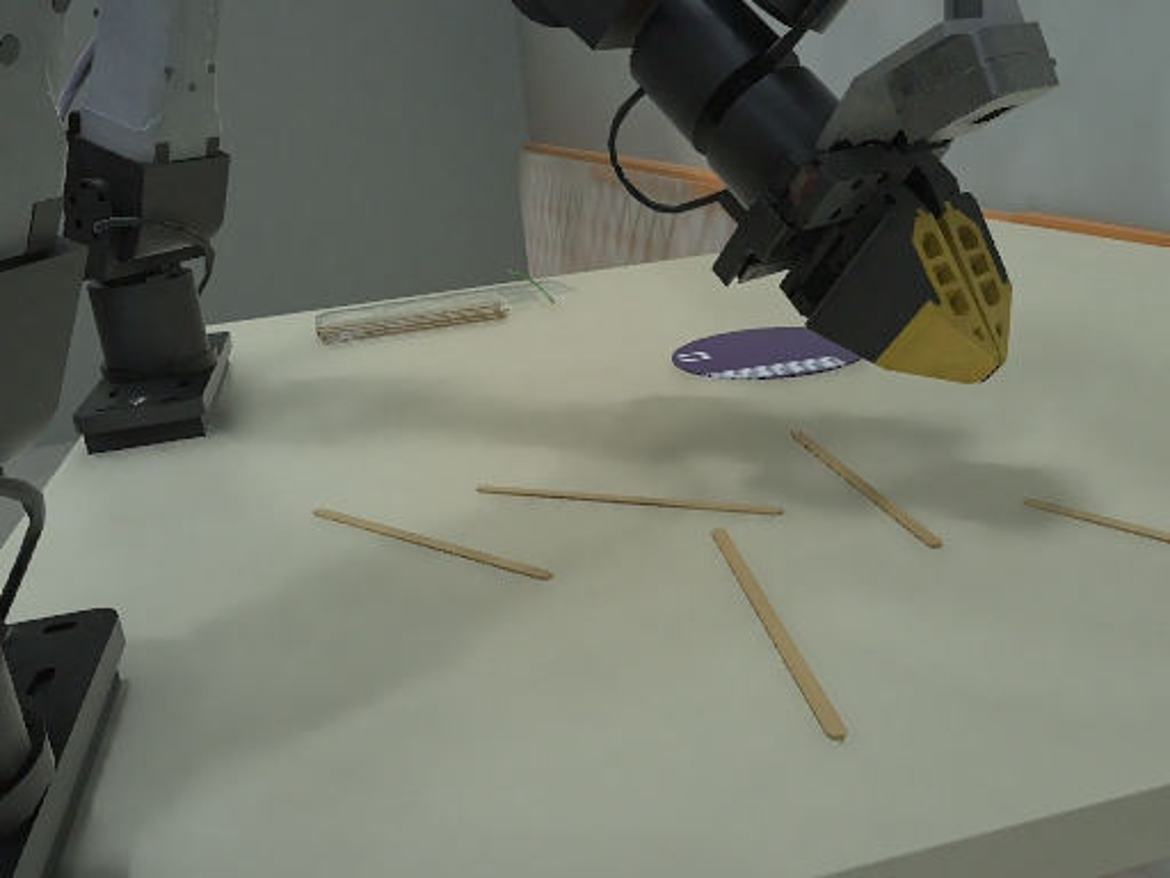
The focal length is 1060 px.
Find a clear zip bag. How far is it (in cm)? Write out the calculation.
Location: (378, 323)
Opposite edges: (317, 336), (561, 281)
Apparent size = sqrt((561 - 317)**2 + (336 - 281)**2) = 250 px
Actual size ~ 20.8 cm
Depth = focal length * actual size / apparent size = 1060 * 20.8 / 250 = 88.2 cm
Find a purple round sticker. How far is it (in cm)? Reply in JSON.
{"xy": [789, 348], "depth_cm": 64.9}
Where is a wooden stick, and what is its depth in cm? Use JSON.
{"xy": [1114, 524], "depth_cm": 37.7}
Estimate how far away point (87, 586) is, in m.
0.421
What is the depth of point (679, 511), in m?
0.433
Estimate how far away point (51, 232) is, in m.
0.219
